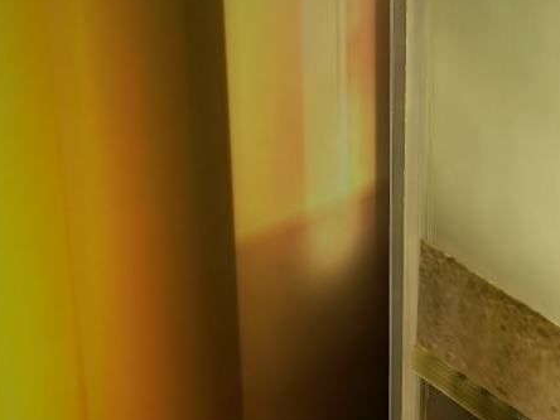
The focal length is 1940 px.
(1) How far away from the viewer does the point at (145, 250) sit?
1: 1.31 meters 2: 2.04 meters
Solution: 1: 1.31 meters
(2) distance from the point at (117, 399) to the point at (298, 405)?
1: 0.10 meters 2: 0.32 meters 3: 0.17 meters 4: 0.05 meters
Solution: 3: 0.17 meters
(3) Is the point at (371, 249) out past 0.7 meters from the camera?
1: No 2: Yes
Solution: 2: Yes
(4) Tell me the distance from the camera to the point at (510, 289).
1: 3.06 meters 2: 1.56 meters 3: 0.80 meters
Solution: 2: 1.56 meters
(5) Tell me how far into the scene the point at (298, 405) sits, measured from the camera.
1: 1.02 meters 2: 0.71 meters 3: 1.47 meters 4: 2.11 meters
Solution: 3: 1.47 meters
